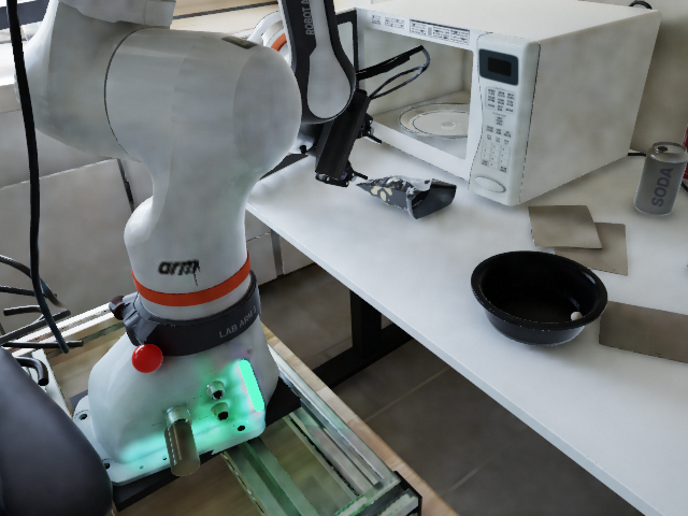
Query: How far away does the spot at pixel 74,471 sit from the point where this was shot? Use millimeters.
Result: 517
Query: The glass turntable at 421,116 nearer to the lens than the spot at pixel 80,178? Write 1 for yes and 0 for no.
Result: 1
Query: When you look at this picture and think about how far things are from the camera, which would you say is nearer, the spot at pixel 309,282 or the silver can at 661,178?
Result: silver can at 661,178
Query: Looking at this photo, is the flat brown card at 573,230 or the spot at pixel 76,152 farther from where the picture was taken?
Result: spot at pixel 76,152
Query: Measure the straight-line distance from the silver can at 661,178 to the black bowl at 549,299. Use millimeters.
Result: 355
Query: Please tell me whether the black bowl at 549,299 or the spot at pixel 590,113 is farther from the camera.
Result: spot at pixel 590,113
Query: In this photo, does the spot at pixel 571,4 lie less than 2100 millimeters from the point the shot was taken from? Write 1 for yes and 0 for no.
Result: 1
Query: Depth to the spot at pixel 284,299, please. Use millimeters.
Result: 2098
